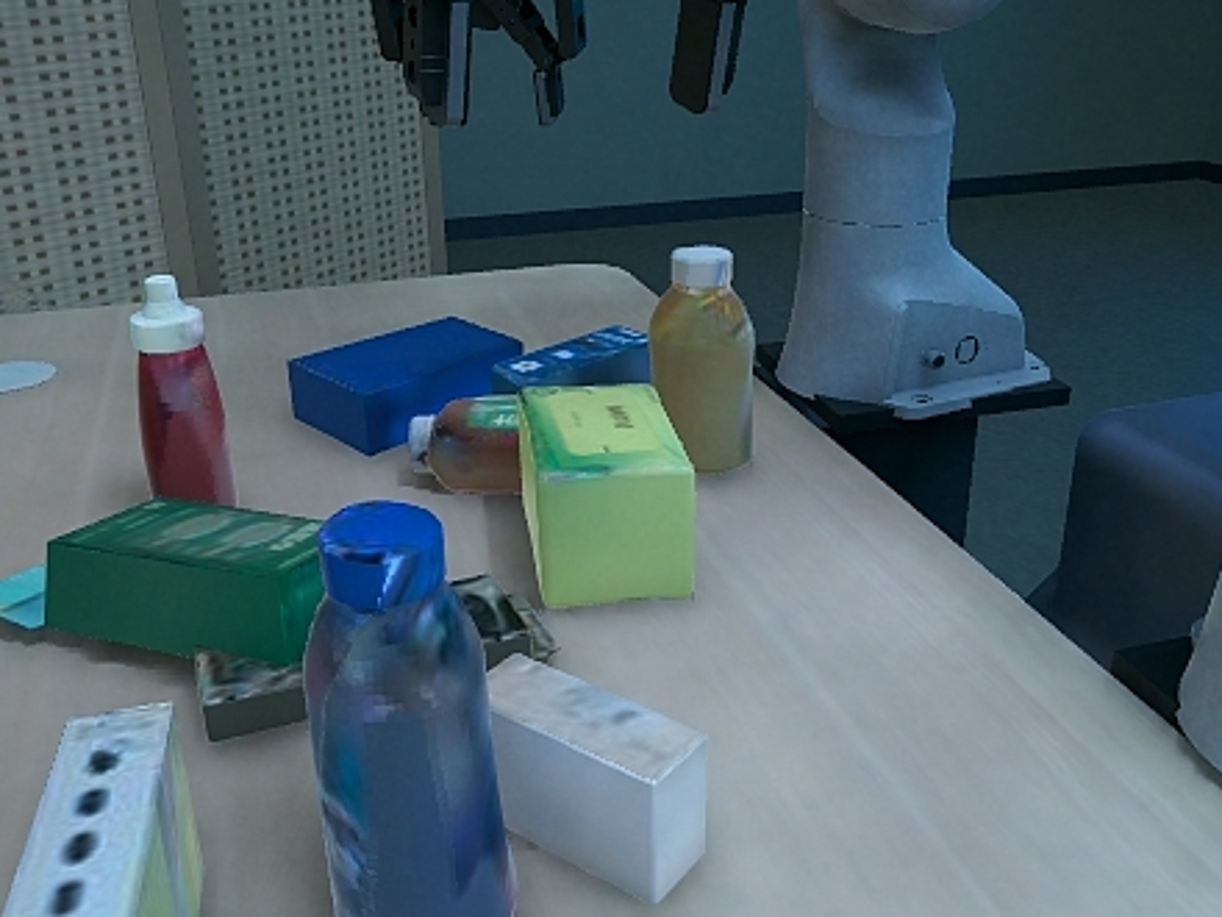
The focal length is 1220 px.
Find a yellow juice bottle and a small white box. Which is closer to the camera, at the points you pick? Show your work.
Yellow juice bottle: pixel (706, 351), depth ≈ 80.7 cm
Small white box: pixel (640, 801), depth ≈ 46.2 cm
Compare the depths: 46.2 < 80.7
Closer to the camera: small white box
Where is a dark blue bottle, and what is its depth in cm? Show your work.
Position in the image: (362, 671)
Edge pixels: (314, 769), (494, 743)
Apparent span = √((494 − 314)² + (769 − 743)²) = 182 px
Real span ≈ 6.2 cm
Depth = focal length × real span / apparent span = 1220 × 6.2 / 182 = 41.6 cm
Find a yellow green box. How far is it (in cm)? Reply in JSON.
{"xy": [592, 468], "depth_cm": 65.7}
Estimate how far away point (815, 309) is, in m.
0.950
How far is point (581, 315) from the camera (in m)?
1.181
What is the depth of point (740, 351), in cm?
81.4
